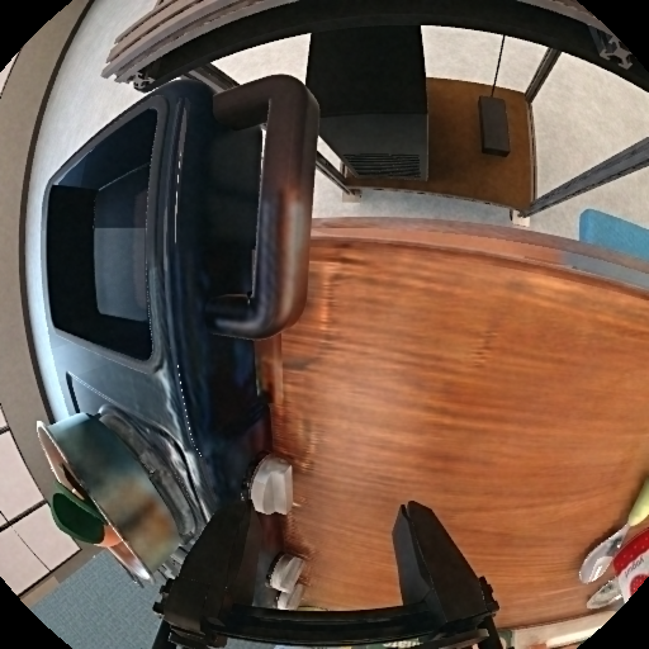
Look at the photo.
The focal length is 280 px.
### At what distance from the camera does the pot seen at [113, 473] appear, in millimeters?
~78 millimeters

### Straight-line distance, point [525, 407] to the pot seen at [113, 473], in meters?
~0.163 meters

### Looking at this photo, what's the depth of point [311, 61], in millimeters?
~269 millimeters

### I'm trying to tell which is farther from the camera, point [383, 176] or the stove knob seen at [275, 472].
point [383, 176]

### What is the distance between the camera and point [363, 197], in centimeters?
~73.8 centimeters

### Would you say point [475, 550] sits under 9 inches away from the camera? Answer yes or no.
yes

